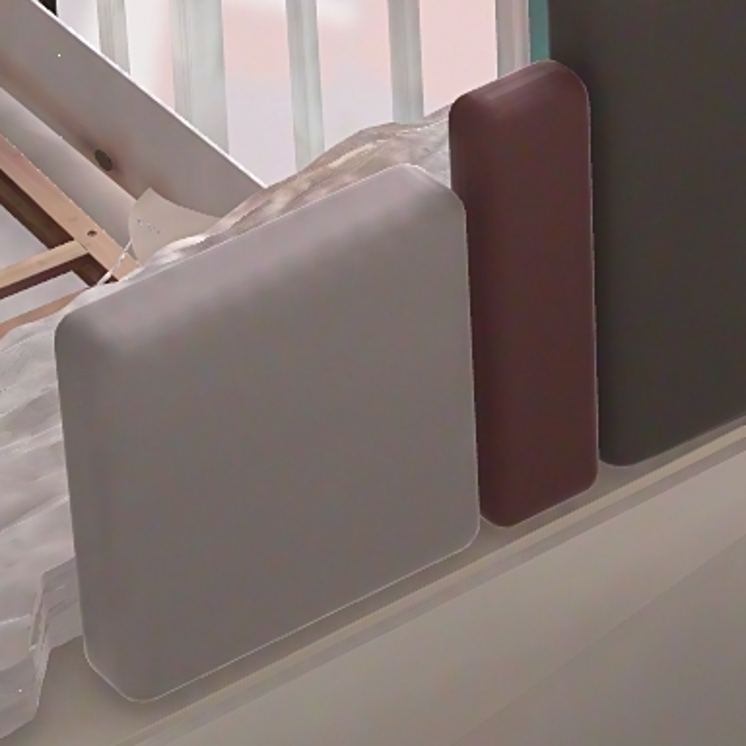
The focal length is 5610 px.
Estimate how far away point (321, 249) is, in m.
2.919
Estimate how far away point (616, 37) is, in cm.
295.5
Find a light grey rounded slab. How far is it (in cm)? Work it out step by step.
Position in the image: (232, 422)
Edges: (72, 523), (471, 343)
Size in pixels = √((471 − 72)² + (523 − 343)²) = 438 px
Physical size ≈ 23.9 cm
Depth = focal length × physical size ÷ size in pixels = 5610 × 23.9 ÷ 438 = 306.1 cm
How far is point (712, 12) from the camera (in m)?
2.983
